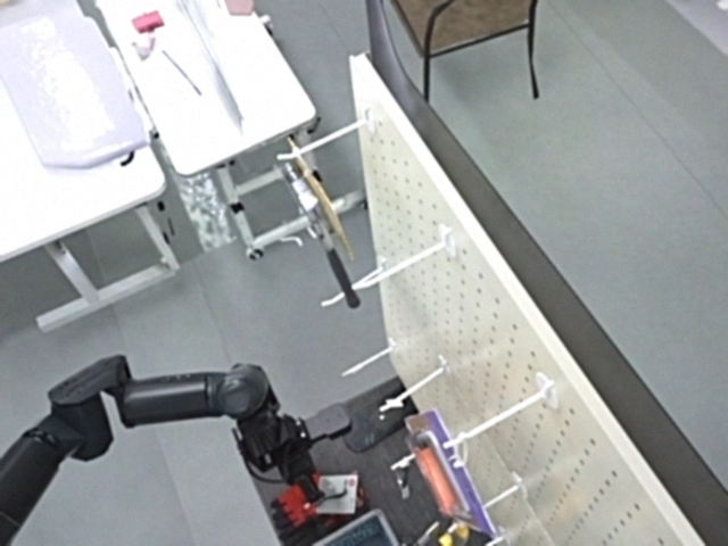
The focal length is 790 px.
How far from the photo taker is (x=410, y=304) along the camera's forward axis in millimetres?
1085

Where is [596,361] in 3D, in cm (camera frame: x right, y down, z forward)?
(20.7, 7.8, 70.5)

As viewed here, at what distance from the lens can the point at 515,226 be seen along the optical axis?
69.9cm

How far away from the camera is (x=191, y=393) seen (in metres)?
1.29

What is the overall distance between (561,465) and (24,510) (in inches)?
30.99

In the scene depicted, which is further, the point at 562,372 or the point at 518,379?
the point at 518,379

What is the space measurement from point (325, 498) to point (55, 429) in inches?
23.50

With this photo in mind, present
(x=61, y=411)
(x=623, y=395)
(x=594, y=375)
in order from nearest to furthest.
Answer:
1. (x=623, y=395)
2. (x=594, y=375)
3. (x=61, y=411)

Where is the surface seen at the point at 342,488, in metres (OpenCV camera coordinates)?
(-0.043, 0.441, 1.622)

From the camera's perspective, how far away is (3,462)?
1162 millimetres

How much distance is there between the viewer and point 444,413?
1214 millimetres

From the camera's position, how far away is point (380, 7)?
2.760 ft

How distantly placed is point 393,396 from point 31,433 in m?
0.78

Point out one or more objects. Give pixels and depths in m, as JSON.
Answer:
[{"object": "hacksaw", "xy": [444, 490], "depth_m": 0.903}, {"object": "hammer", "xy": [313, 203], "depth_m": 0.860}]

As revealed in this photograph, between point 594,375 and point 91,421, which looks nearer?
point 594,375

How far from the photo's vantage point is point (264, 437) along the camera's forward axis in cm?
130.1

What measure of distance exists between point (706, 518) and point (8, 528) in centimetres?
86.5

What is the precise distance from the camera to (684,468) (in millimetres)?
623
